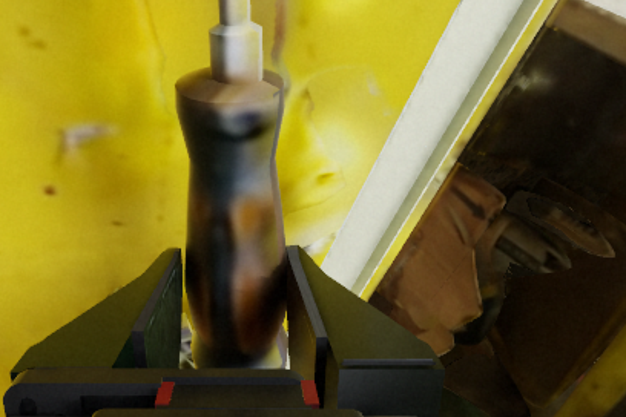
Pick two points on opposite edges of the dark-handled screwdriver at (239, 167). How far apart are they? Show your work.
True size: about 2.6 cm
Edges: (189, 168), (276, 167)
Size in the image = sqrt((276 - 189)^2 + (168 - 167)^2) = 87 px
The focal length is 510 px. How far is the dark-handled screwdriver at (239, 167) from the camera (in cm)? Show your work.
Depth = focal length * true size / size in the image = 510 * 2.6 / 87 = 15.2 cm
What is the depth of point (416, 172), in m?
0.26
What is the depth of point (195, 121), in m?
0.14
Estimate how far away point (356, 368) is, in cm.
10.6
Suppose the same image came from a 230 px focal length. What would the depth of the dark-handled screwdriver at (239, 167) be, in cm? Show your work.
Depth = focal length * true size / size in the image = 230 * 2.6 / 87 = 6.9 cm
